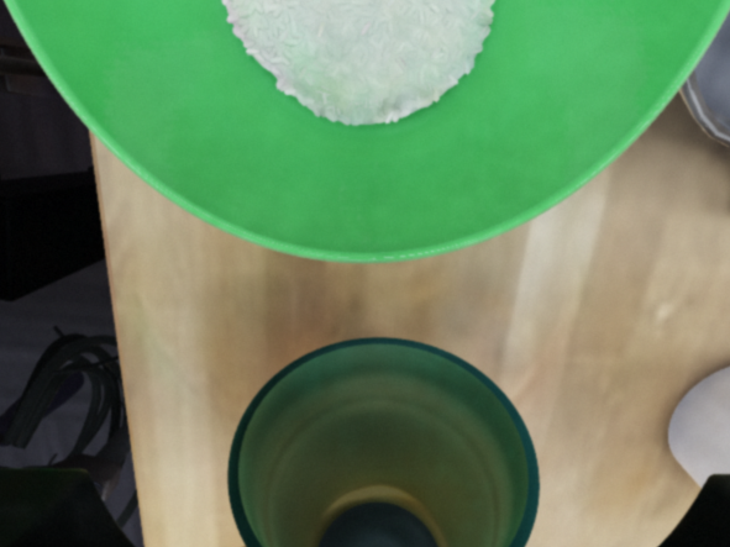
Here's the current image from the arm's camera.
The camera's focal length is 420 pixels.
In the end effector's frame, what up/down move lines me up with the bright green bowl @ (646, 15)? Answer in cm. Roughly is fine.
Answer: up 16
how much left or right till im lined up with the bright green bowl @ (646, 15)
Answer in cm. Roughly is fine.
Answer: right 6
